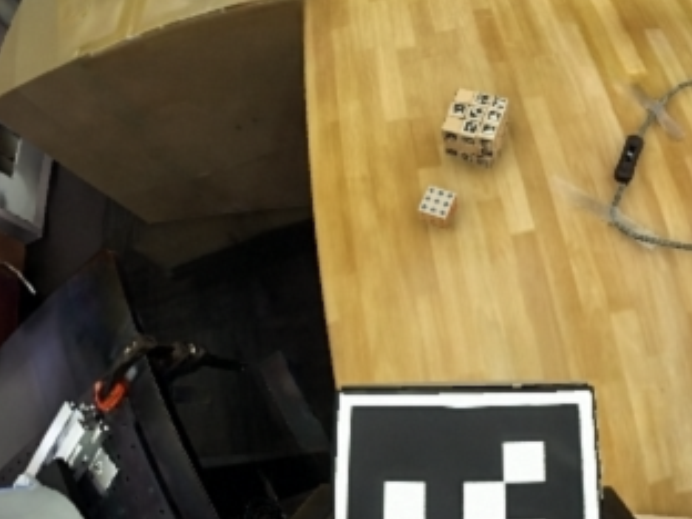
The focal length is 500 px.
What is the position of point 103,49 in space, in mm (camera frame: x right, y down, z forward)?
(-455, -380, 791)

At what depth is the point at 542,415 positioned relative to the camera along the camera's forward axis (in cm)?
9.2

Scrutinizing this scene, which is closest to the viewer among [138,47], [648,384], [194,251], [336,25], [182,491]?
[648,384]

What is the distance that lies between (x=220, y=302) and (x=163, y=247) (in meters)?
0.304

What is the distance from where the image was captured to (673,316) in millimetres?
418

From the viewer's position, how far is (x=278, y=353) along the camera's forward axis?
1.240 meters

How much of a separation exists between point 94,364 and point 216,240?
94.6 centimetres

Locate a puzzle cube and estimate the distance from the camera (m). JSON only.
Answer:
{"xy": [486, 116], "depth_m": 0.480}

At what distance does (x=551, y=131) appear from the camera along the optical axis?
0.518 m

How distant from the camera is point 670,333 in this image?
413 mm

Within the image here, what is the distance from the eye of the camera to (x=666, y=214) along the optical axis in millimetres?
452

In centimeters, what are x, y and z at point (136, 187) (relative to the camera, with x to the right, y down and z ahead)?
(-59.4, -21.0, 132.3)

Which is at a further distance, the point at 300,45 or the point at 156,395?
the point at 300,45

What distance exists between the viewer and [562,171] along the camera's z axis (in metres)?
0.499

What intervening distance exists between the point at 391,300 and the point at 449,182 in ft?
0.468

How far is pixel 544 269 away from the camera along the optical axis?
1.542 feet

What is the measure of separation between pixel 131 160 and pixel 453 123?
37.73 inches

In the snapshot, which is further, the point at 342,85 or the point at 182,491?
the point at 342,85
